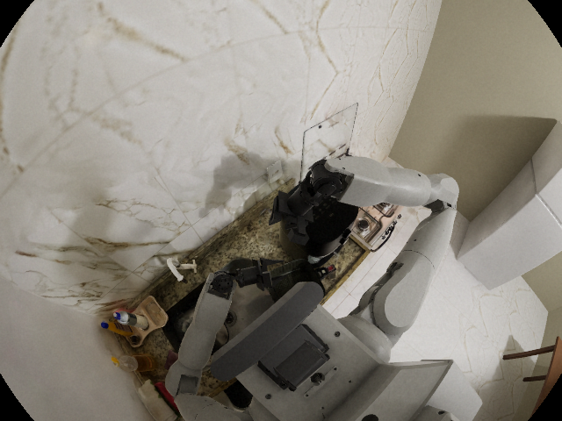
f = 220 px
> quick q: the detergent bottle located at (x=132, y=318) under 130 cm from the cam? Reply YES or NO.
YES.
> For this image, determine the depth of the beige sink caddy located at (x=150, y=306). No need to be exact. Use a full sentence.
From the lens, the beige sink caddy located at (x=150, y=306) is about 84 cm away.
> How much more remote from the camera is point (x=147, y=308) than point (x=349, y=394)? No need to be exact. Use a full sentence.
The camera's distance to point (x=147, y=308) is greater than its distance to point (x=349, y=394) by 58 cm.
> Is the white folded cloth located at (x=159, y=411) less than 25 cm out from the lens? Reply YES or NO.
NO.
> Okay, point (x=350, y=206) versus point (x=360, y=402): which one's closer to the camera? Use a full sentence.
Looking at point (x=350, y=206) and point (x=360, y=402), the camera sits closer to point (x=360, y=402).
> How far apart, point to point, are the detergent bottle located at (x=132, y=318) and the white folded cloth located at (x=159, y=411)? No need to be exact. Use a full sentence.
A string stretched from the detergent bottle located at (x=132, y=318) to the white folded cloth located at (x=159, y=411) would measure 39 cm.
